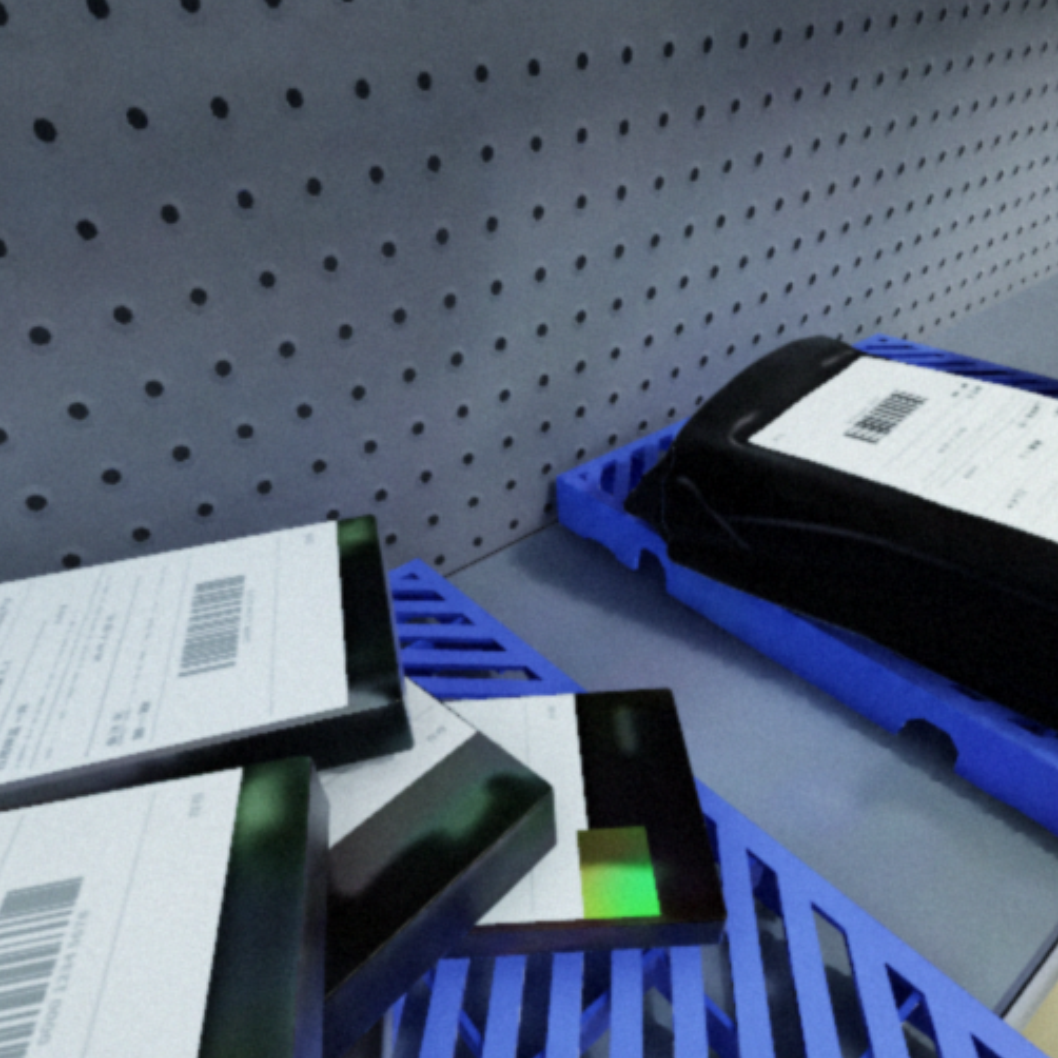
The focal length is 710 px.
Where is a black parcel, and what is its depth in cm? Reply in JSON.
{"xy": [1046, 565], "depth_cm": 21.7}
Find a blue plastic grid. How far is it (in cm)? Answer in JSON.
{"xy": [1004, 766], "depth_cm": 24.4}
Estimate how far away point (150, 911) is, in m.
0.123
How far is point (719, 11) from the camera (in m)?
0.313
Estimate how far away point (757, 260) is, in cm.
41.5
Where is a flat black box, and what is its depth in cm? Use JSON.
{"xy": [612, 749], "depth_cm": 20.5}
